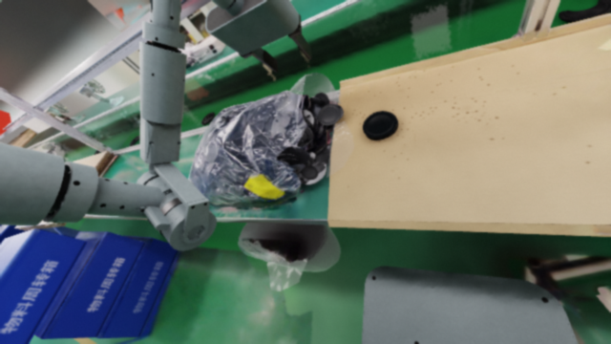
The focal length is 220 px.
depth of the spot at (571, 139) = 36.9 cm
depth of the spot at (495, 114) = 44.9 cm
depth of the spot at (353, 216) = 47.2 cm
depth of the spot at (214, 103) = 115.8 cm
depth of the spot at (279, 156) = 52.2 cm
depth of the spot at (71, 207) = 22.3 cm
